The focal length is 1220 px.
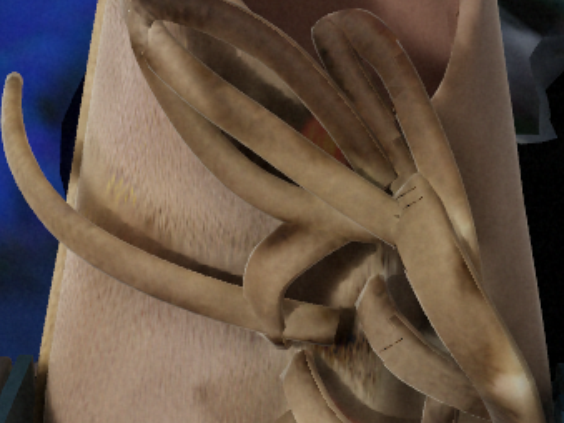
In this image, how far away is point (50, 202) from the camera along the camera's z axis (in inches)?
5.78

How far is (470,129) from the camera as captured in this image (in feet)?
0.470

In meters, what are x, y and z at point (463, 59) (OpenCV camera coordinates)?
(0.021, -0.018, 0.145)

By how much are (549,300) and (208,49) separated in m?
0.168

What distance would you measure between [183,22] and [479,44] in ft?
0.129

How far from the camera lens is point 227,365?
142 mm

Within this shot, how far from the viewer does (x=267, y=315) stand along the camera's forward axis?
5.15 inches

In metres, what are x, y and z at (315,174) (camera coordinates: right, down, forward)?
(0.003, -0.004, 0.124)

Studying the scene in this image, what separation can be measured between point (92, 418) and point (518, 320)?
0.179 feet

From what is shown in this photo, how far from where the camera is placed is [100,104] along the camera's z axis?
0.525 ft

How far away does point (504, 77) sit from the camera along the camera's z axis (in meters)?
0.157

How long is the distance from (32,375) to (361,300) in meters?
0.053

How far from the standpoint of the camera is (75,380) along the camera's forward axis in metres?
0.150

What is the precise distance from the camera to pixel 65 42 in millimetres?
273

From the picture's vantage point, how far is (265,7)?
0.184 metres

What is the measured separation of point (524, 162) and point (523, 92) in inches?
0.82

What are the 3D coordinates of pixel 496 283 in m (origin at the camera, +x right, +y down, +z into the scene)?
(0.026, 0.009, 0.148)
